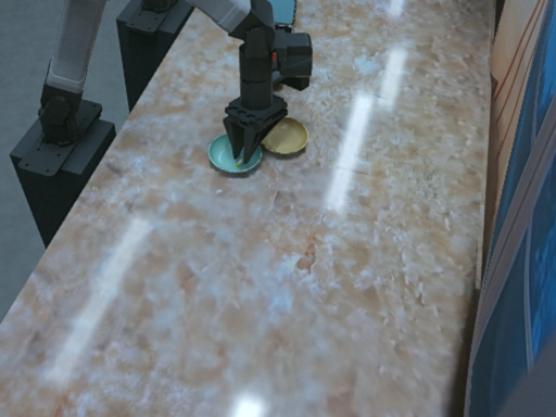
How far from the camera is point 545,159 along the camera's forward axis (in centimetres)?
39.3

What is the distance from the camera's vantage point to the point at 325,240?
103.3cm

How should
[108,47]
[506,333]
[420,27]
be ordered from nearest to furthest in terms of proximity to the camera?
[506,333]
[420,27]
[108,47]

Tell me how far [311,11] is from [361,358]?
0.89 meters

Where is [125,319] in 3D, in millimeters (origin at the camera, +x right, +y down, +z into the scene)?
(-231, 168, 910)

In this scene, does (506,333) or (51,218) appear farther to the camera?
(51,218)

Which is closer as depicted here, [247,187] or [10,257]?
[247,187]

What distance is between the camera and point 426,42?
1.41 m

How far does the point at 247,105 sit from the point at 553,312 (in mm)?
786

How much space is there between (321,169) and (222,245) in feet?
0.84

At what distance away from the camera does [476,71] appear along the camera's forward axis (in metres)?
1.36

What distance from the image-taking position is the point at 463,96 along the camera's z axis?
130.1 cm

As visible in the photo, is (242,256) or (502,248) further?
(242,256)

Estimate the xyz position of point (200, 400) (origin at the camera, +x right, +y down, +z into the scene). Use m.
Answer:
(-0.109, 0.269, 0.845)

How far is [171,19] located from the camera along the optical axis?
1.38m

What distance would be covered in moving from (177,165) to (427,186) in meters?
0.47

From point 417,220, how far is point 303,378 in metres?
0.37

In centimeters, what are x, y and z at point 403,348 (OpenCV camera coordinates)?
(19.2, 21.4, 92.1)

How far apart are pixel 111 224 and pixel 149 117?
0.862 ft

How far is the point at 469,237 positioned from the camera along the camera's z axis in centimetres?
106.5

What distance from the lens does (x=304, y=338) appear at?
3.008 ft

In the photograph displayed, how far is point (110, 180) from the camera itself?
1072 mm

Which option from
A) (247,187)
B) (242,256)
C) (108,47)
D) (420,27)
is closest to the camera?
(242,256)
